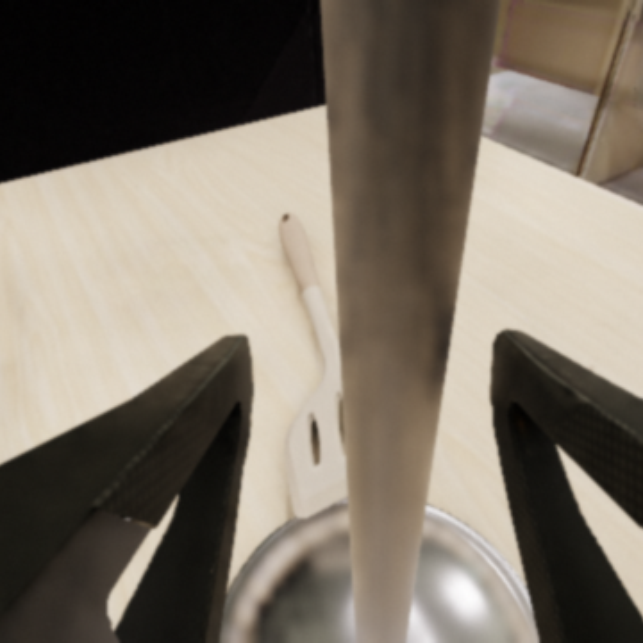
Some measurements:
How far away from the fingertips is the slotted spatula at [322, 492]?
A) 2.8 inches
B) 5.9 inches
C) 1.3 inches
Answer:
B) 5.9 inches
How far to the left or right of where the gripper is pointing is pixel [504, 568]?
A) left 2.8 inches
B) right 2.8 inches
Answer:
B) right 2.8 inches
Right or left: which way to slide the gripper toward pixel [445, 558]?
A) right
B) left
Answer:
A) right
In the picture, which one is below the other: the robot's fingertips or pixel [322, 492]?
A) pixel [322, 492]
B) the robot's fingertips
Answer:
A) pixel [322, 492]
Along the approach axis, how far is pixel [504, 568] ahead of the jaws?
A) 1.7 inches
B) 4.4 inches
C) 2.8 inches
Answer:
A) 1.7 inches
